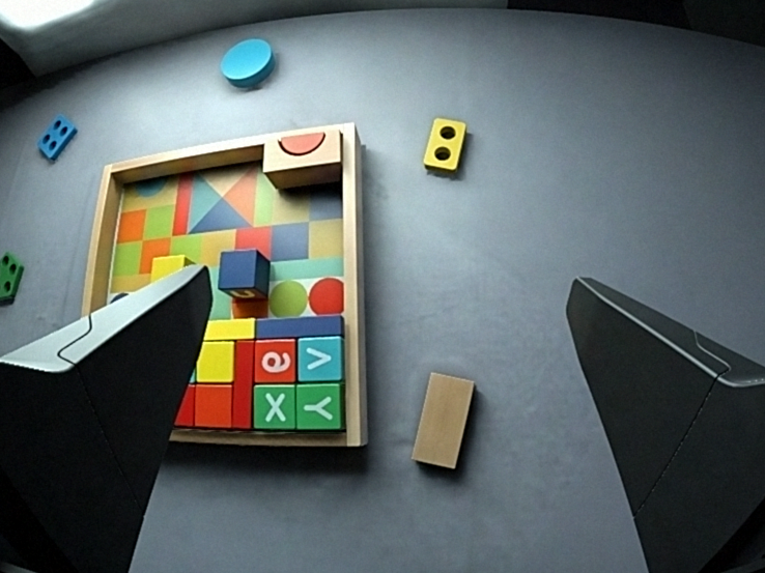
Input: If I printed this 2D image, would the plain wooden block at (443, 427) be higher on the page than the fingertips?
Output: no
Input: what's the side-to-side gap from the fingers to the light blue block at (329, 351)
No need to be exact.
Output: 3 cm to the left
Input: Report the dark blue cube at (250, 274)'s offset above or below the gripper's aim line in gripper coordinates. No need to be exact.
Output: 10 cm down
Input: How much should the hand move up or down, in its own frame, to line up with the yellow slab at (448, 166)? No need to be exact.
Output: 4 cm down
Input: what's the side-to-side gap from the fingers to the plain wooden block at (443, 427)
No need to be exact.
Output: 4 cm to the right
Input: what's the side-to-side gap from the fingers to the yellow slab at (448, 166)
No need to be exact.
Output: 5 cm to the right
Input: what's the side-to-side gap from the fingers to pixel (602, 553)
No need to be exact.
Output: 16 cm to the right
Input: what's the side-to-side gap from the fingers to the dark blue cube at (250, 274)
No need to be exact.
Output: 9 cm to the left
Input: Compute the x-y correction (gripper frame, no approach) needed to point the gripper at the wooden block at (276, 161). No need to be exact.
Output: 8 cm to the left, 3 cm down
